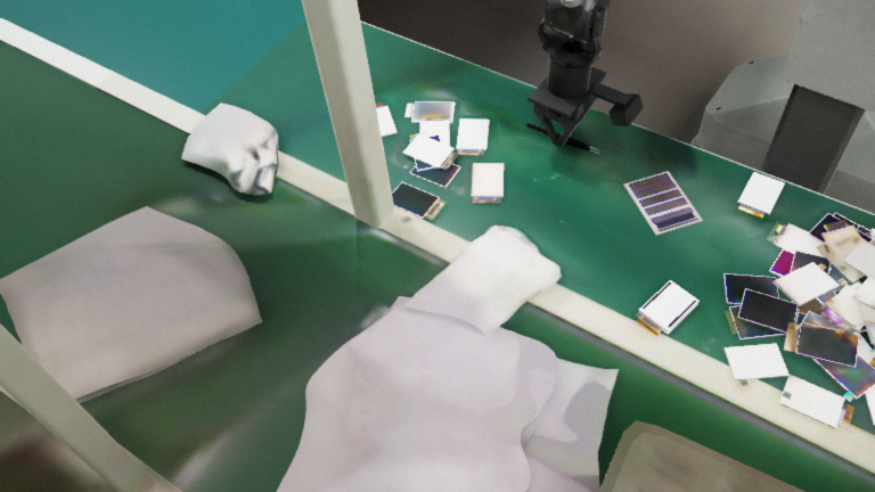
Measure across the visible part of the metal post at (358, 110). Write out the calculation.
Real size: about 5.6 cm
Opposite edges: (330, 117), (375, 106)
Size in the image = sqrt((375 - 330)^2 + (117 - 106)^2) = 46 px
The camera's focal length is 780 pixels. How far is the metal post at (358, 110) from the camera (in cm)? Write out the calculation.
Distance = focal length * real size / size in the image = 780 * 5.6 / 46 = 95.0 cm
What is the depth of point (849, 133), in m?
1.370
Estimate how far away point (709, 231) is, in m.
1.041
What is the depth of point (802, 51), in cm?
129.1
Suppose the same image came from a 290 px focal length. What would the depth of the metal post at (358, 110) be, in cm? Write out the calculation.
Distance = focal length * real size / size in the image = 290 * 5.6 / 46 = 35.3 cm
